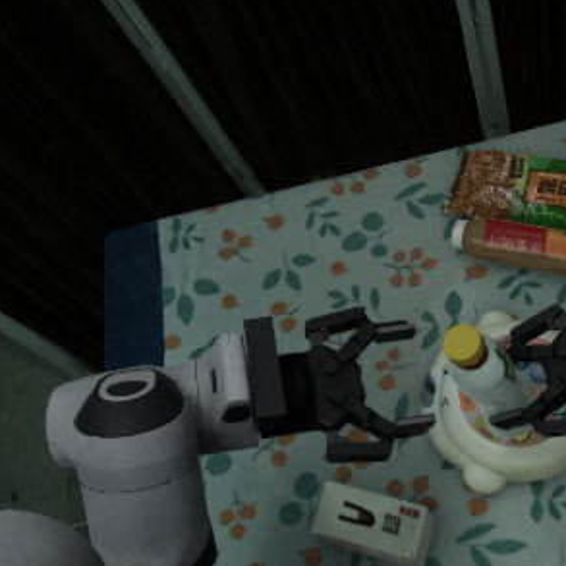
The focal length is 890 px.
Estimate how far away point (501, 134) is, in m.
1.977
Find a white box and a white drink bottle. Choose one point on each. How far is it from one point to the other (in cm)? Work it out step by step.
White box: pixel (362, 522), depth ≈ 102.0 cm
White drink bottle: pixel (509, 395), depth ≈ 85.7 cm
Gap in the image plane ≈ 21.4 cm
Depth gap = 102.0 - 85.7 = 16.3 cm
Straight-line distance = sqrt(gap in the image plane^2 + depth gap^2) = sqrt(21.4^2 + 16.3^2) = 26.9 cm
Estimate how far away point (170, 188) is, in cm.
166.5
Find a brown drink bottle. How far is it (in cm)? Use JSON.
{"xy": [509, 240], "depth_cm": 112.2}
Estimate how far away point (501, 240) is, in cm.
112.5
